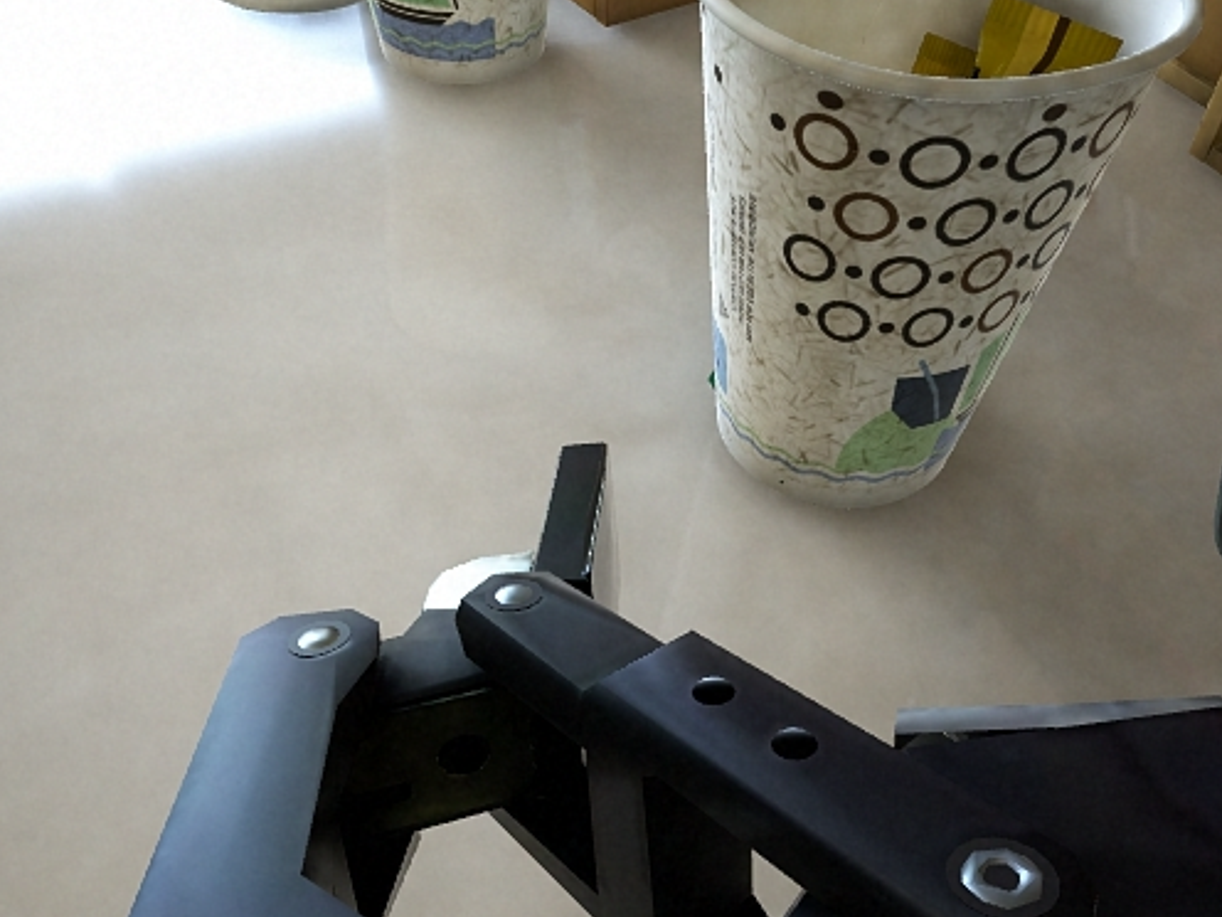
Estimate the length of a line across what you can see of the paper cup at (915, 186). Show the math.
Actual size ≈ 7.5 cm
Edges: (702, 60), (1051, 267)
Apparent size = √((1051 - 702)² + (267 - 60)²) = 406 px
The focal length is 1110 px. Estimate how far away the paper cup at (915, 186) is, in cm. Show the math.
Depth = focal length × actual size / apparent size = 1110 × 7.5 / 406 = 20.5 cm
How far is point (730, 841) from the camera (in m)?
0.10
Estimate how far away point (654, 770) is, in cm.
8.8
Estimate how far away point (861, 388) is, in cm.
22.1
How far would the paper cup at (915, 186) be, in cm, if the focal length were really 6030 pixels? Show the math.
Depth = focal length × actual size / apparent size = 6030 × 7.5 / 406 = 111.4 cm
